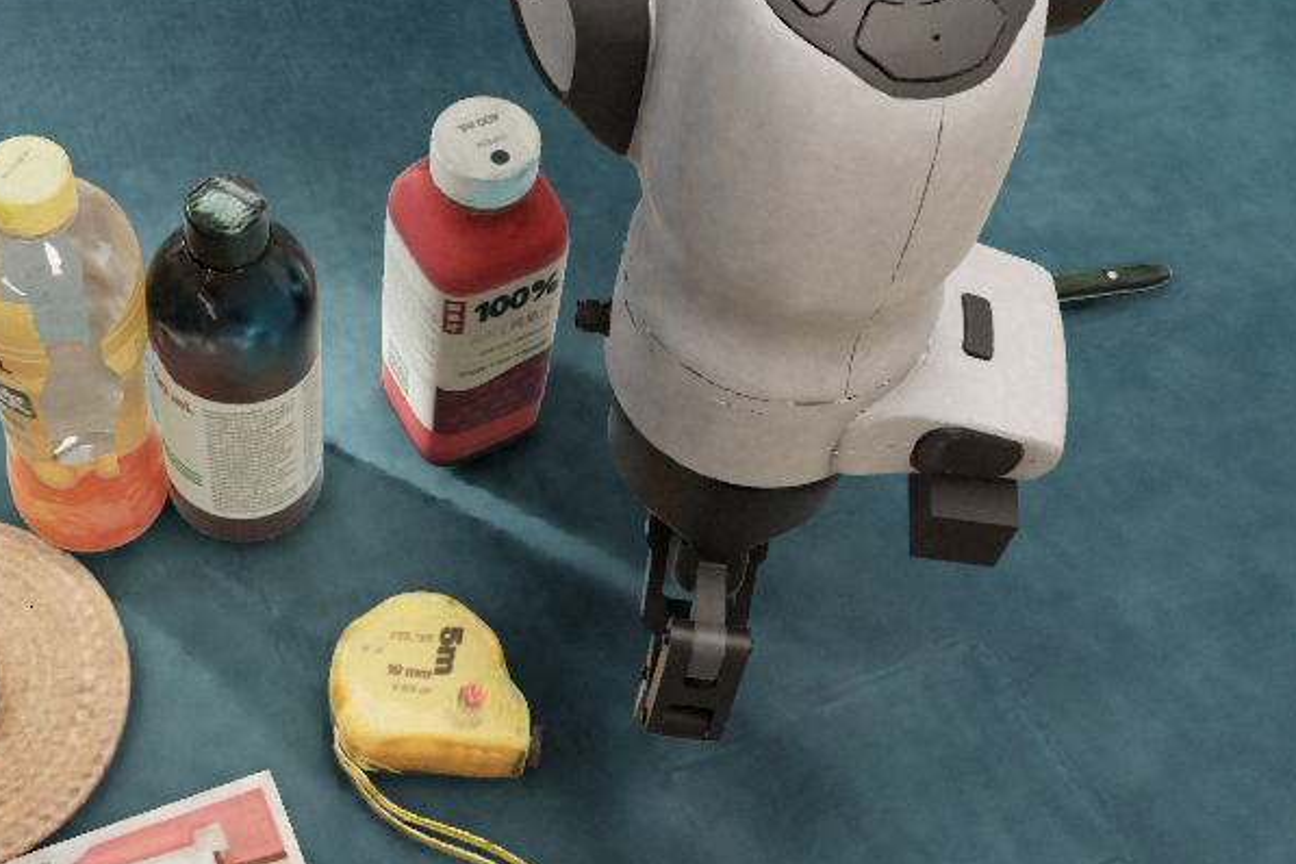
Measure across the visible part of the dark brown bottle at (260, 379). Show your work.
Actual span ≈ 6.3 cm
Edges: (154, 384), (321, 377)
Apparent span = √((321 - 154)² + (384 - 377)²) = 167 px
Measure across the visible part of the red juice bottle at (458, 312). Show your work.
Actual span ≈ 7.4 cm
Edges: (382, 308), (557, 318)
Apparent span = √((557 - 382)² + (318 - 308)²) = 175 px
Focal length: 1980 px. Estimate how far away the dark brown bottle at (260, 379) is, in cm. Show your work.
Depth = focal length × actual span / apparent span = 1980 × 6.3 / 167 = 74.7 cm
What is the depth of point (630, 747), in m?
0.792
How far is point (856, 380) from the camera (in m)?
0.517
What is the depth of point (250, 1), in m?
0.997
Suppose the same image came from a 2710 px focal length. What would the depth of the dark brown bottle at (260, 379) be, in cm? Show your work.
Depth = focal length × actual span / apparent span = 2710 × 6.3 / 167 = 102.2 cm
